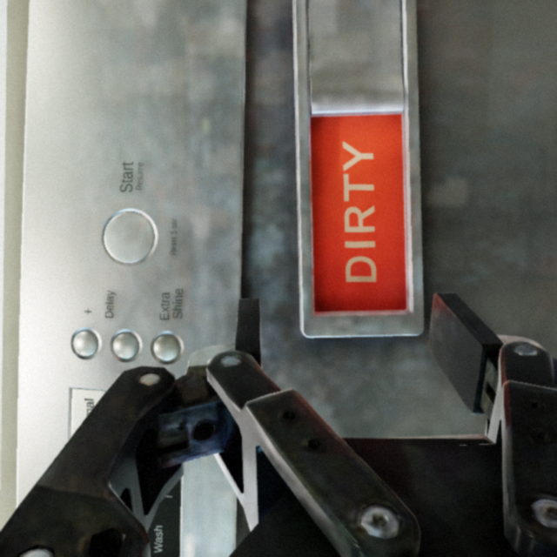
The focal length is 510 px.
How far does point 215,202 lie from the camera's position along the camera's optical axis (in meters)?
0.194

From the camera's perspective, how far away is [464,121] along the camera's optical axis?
0.209 m

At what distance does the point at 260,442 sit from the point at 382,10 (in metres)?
0.176

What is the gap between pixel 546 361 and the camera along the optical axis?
0.396ft

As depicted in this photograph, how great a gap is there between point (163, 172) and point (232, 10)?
68 mm

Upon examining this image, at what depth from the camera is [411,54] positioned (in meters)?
0.197

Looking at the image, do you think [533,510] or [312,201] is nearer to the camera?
[533,510]

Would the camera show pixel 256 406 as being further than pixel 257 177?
No

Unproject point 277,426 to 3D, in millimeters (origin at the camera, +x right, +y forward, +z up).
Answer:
(0, 92, -27)

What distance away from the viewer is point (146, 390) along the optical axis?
0.111 m

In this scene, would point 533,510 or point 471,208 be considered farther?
point 471,208

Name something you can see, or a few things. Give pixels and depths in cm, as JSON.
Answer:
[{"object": "dirty clean magnet sign", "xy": [365, 265], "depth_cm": 20.3}]

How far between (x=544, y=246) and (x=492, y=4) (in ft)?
0.336

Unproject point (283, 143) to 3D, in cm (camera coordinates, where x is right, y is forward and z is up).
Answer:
(0.2, 20.9, 5.5)

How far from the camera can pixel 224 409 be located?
0.393 ft

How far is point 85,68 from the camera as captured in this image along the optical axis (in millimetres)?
202

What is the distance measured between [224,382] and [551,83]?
0.188m

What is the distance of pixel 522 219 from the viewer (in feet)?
0.682
